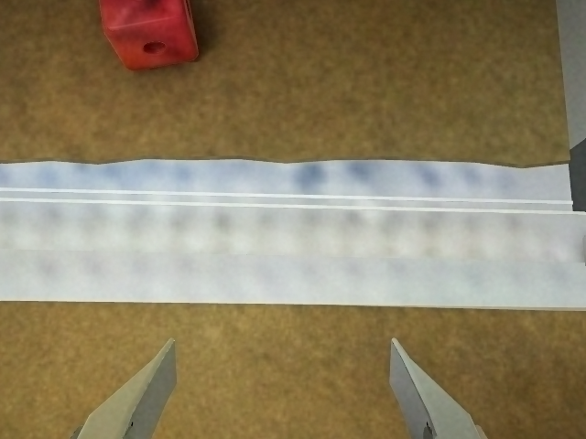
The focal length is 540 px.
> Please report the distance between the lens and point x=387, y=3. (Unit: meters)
I'd estimate 0.251 meters.
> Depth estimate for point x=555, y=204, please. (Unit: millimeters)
It's roughly 232 millimeters from the lens.
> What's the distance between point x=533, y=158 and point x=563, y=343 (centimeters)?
Straight line: 28.1 centimeters.
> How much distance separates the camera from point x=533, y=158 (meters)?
The depth is 0.234 meters.
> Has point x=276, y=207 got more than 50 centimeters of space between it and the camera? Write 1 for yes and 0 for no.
0
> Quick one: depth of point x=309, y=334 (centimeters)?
Around 45.7 centimeters.
